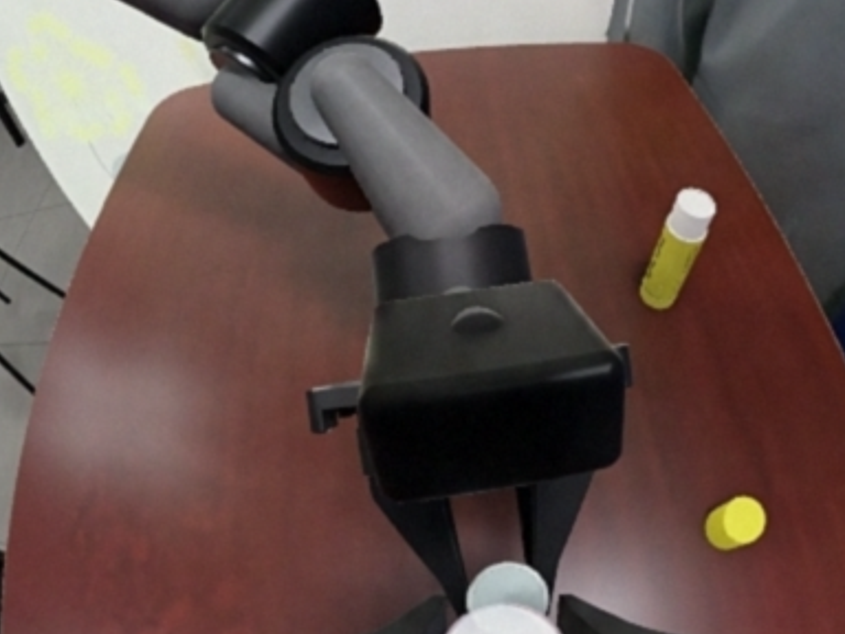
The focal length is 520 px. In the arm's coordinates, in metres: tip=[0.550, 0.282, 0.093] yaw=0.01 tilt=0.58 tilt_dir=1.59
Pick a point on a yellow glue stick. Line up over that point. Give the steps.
Yellow glue stick: at (663, 287)
Where the gripper would land: (498, 615)
Gap right in the image ≈ 0.109 m
Gap up in the image ≈ 0.181 m
Image right, in the arm's axes = (cos(yaw), sin(yaw)) = (cos(0.01), sin(0.01)) = (1.000, 0.010)
Image up, in the arm's axes = (-sin(yaw), cos(yaw)) = (-0.010, 1.000)
Move = gap right × image right + gap up × image up = 0.109 × (1.000, 0.010) + 0.181 × (-0.010, 1.000) = (0.107, 0.182) m
Target = tip + move = (0.550, 0.282) + (0.107, 0.182) = (0.657, 0.464) m
Length of the move = √(0.107² + 0.182²) = 0.211 m
Lined up already (within 0.02 m)? 0.211 ≥ 0.02, so no
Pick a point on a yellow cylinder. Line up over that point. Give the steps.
Yellow cylinder: at (722, 525)
Where the gripper would land: (498, 615)
Gap right in the image ≈ 0.117 m
Gap up in the image ≈ 0.033 m
Image right, in the arm's axes = (cos(yaw), sin(yaw)) = (cos(0.01), sin(0.01)) = (1.000, 0.010)
Image up, in the arm's axes = (-sin(yaw), cos(yaw)) = (-0.010, 1.000)
Move = gap right × image right + gap up × image up = 0.117 × (1.000, 0.010) + 0.033 × (-0.010, 1.000) = (0.117, 0.034) m
Target = tip + move = (0.550, 0.282) + (0.117, 0.034) = (0.667, 0.316) m
Length of the move = √(0.117² + 0.034²) = 0.122 m
Lined up already (within 0.02 m)? 0.122 ≥ 0.02, so no
